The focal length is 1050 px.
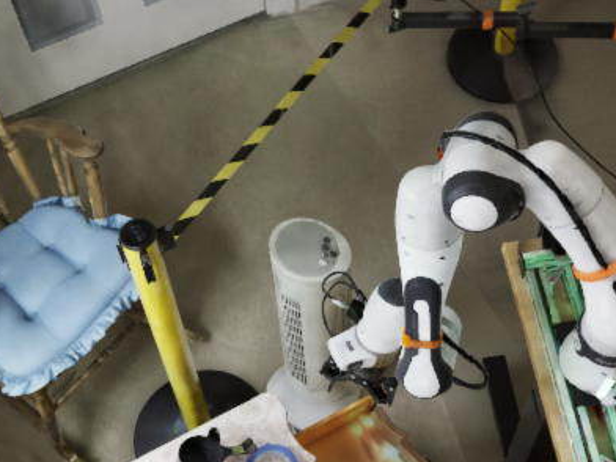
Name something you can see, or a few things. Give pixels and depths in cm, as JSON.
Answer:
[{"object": "black measuring cup", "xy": [190, 456], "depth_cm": 201.9}]

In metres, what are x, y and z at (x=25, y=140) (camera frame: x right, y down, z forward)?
(-0.859, -0.276, 3.223)

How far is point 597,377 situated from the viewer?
188.4 centimetres

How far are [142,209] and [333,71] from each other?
2.471 feet

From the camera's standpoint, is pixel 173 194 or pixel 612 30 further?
pixel 173 194

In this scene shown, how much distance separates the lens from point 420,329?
5.668 ft

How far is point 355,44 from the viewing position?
335.7 centimetres

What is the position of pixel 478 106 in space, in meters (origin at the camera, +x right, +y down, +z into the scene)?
(0.525, -0.385, 3.212)

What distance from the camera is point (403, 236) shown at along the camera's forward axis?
1.68 metres

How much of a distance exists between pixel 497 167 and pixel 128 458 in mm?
1533

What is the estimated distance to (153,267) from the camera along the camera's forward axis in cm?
189.8

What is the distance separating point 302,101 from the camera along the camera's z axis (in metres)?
3.25

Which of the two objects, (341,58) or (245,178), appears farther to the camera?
(341,58)

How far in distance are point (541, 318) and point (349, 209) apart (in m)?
1.10

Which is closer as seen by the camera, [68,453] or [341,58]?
[68,453]

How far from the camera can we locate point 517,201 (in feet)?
5.03

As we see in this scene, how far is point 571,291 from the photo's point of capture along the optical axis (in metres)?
2.06

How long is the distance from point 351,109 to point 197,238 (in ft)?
2.08
